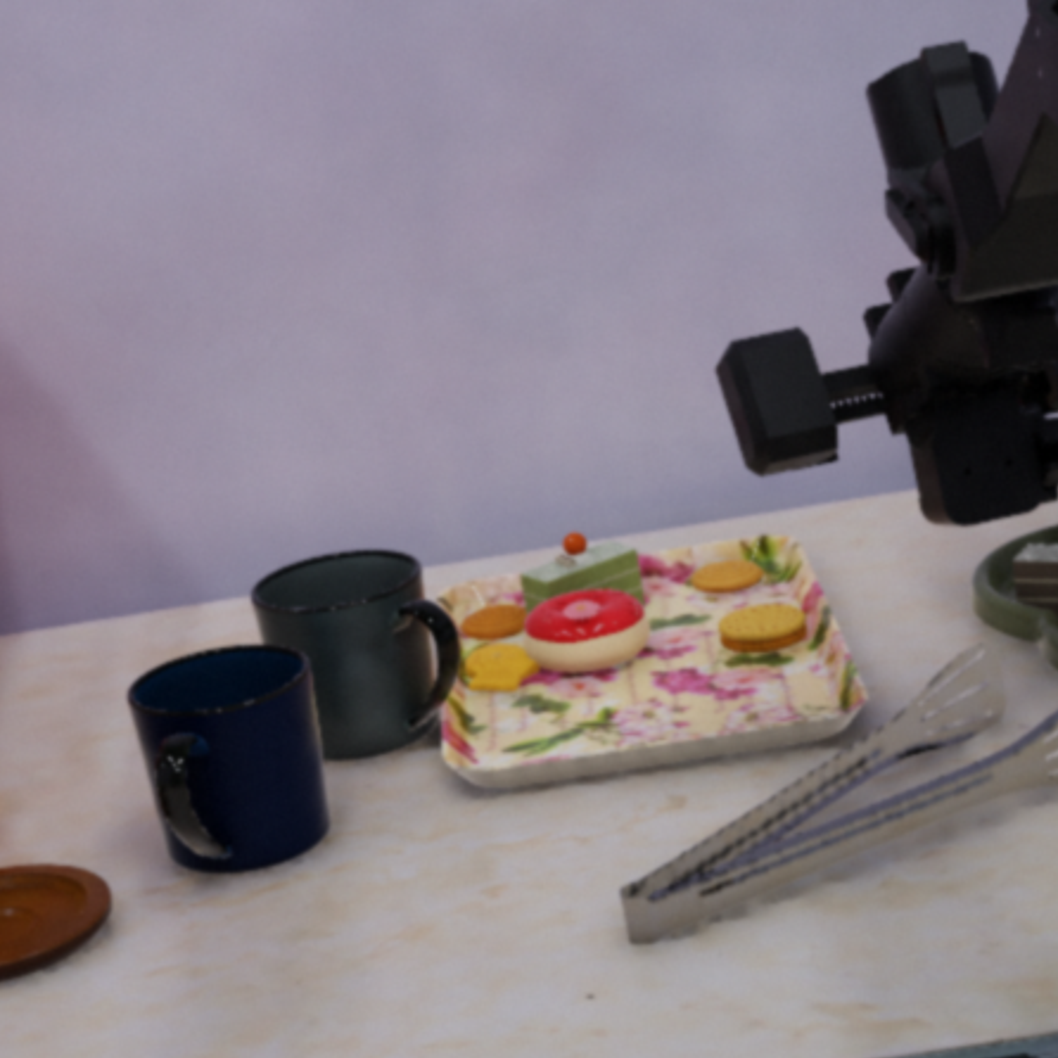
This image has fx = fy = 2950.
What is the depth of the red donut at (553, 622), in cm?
160.5
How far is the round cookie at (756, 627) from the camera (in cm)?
157.6
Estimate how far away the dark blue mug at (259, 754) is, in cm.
141.7
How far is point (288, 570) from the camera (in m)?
1.584
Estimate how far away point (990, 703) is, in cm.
143.9
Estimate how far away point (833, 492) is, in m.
1.841
